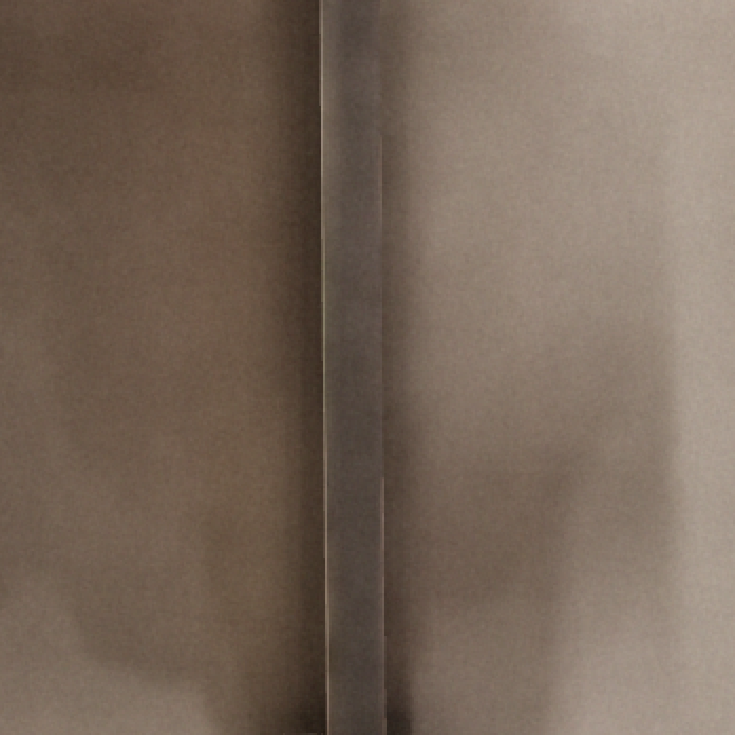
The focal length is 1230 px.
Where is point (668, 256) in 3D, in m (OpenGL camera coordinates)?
(0.035, 0.013, -0.142)

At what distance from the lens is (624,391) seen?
0.14m

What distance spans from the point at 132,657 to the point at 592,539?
0.06 m

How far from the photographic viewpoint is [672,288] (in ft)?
0.47

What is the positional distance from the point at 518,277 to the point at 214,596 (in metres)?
0.05

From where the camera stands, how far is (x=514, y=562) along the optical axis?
0.14 metres

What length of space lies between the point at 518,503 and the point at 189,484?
39mm

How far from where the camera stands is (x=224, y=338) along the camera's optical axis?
14.3 cm

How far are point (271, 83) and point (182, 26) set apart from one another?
0.039 ft

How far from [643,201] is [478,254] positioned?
0.02 meters

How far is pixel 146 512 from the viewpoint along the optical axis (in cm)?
14.4

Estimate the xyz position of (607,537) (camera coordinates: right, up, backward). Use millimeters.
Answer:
(28, -20, -145)

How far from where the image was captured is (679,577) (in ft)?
0.48

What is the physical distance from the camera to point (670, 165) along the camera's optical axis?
0.14 meters

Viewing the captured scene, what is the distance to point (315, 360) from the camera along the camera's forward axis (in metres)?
0.14

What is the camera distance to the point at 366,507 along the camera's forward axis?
0.391 ft

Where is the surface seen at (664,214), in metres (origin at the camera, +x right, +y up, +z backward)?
(0.034, 0.018, -0.142)

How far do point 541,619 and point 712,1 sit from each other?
7.4 centimetres
